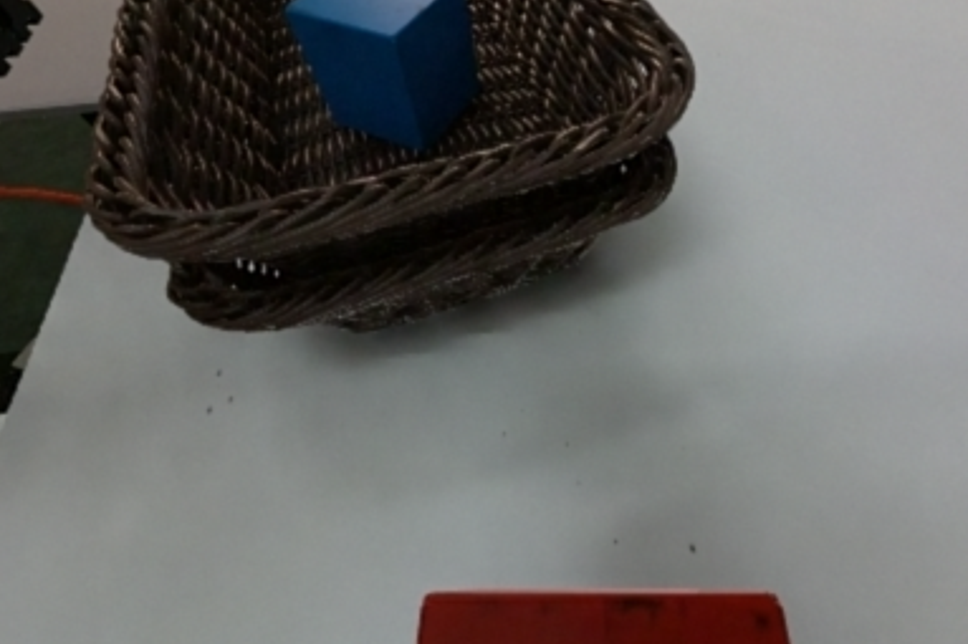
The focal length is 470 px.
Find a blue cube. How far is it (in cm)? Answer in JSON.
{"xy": [413, 46], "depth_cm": 17.9}
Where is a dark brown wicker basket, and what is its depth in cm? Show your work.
Pixel: (296, 306)
Endpoints: (192, 318), (667, 195)
Span in pixels = sqrt((667 - 192)^2 + (318 - 195)^2) = 491 px
Actual span ≈ 16.9 cm
Distance = focal length * actual span / span in pixels = 470 * 16.9 / 491 = 16.2 cm
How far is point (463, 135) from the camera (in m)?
0.223
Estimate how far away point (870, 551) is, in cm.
18.0
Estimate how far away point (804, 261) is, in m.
0.249
